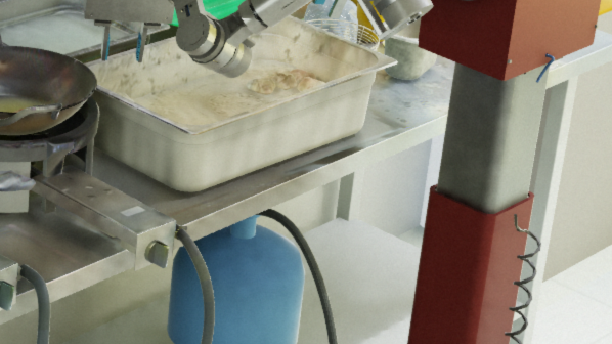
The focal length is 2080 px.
camera-to-wok near (x=37, y=79) distance ... 3.53 meters
camera range to the gas hose near (x=210, y=305) ... 3.29 meters
line length the gas hose near (x=210, y=305) to the wok near (x=37, y=79) ... 0.53 meters
viewer distance to pixel (x=476, y=56) ... 3.32 meters
pixel (x=507, y=101) distance from lens ... 3.40 meters
estimated depth of pixel (x=72, y=77) ... 3.51 meters
pixel (x=267, y=33) distance from pixel (x=49, y=92) ... 0.56 meters
estimated depth of pixel (x=267, y=33) ... 3.92 meters
